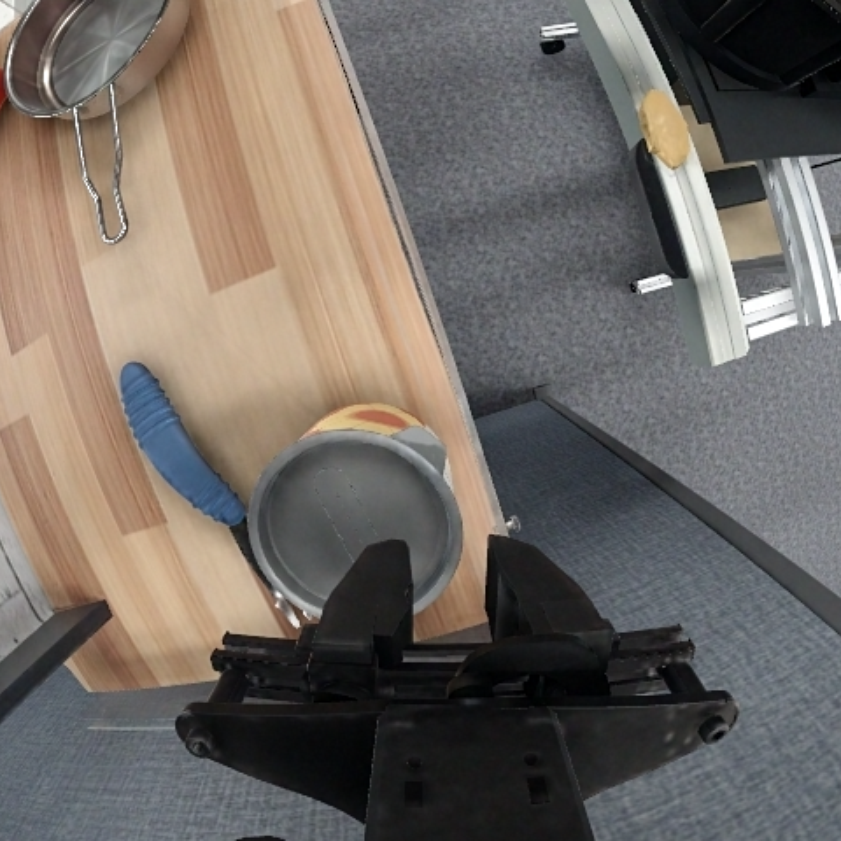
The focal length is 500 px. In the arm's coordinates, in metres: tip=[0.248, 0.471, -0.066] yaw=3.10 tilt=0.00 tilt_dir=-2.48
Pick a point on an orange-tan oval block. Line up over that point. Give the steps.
Orange-tan oval block: at (661, 141)
Where the gripper would land: (447, 537)
Offset right in the image: about 0.089 m
Offset up in the image: about 0.145 m
Image right, in the arm's axes = (cos(yaw), sin(yaw)) = (cos(3.10), sin(3.10)) = (-0.999, 0.042)
Image up, in the arm's axes = (-sin(yaw), cos(yaw)) = (-0.042, -0.999)
Move = offset right * image right + offset up * image up = 0.089 * (-0.999, 0.042) + 0.145 * (-0.042, -0.999) = (-0.095, -0.141) m
New position = tip + move = (0.248, 0.471) + (-0.095, -0.141) = (0.153, 0.330) m
Distance to move = sqrt((-0.095)^2 + (-0.141)^2) = 0.170 m
Lined up to begin with (within 0.02 m)? 0.170 >= 0.02, so no
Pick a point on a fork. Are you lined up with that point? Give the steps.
Fork: at (141, 407)
Where the gripper would land: (447, 537)
Offset right in the image: about -0.123 m
Offset up in the image: about 0.036 m
Image right, in the arm's axes = (cos(yaw), sin(yaw)) = (cos(3.10), sin(3.10)) = (-0.999, 0.042)
Image up, in the arm's axes = (-sin(yaw), cos(yaw)) = (-0.042, -0.999)
Move = offset right * image right + offset up * image up = -0.123 * (-0.999, 0.042) + 0.036 * (-0.042, -0.999) = (0.121, -0.041) m
New position = tip + move = (0.248, 0.471) + (0.121, -0.041) = (0.369, 0.430) m
Distance to move = sqrt(0.121^2 + (-0.041)^2) = 0.128 m
Lined up (within 0.02 m)? 0.128 >= 0.02, so no
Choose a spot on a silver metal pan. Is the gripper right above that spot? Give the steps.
Silver metal pan: at (111, 62)
Where the gripper would land: (447, 537)
Offset right in the image: about -0.157 m
Offset up in the image: about 0.202 m
Image right, in the arm's axes = (cos(yaw), sin(yaw)) = (cos(3.10), sin(3.10)) = (-0.999, 0.042)
Image up, in the arm's axes = (-sin(yaw), cos(yaw)) = (-0.042, -0.999)
Move = offset right * image right + offset up * image up = -0.157 * (-0.999, 0.042) + 0.202 * (-0.042, -0.999) = (0.148, -0.208) m
New position = tip + move = (0.248, 0.471) + (0.148, -0.208) = (0.396, 0.263) m
Distance to move = sqrt(0.148^2 + (-0.208)^2) = 0.255 m
Lined up (within 0.02 m)? 0.255 >= 0.02, so no
